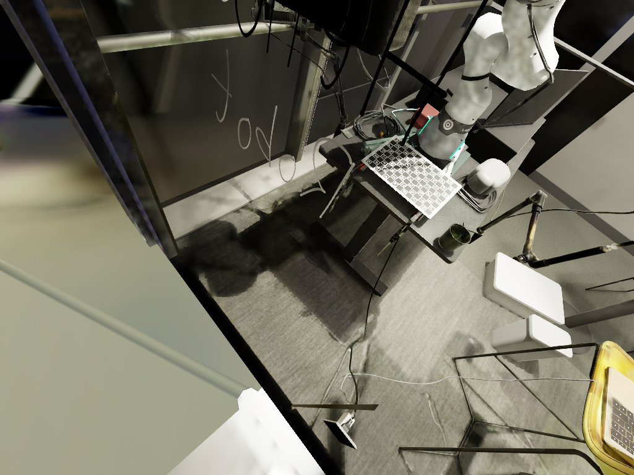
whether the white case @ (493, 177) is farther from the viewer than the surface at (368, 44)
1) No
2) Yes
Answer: 2)
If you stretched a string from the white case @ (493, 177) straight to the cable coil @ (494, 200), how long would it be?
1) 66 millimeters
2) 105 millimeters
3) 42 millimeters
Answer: 2)
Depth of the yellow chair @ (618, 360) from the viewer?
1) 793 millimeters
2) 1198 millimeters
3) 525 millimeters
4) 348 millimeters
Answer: 1)
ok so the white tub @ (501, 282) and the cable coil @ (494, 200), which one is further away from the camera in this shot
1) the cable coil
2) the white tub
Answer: 2)
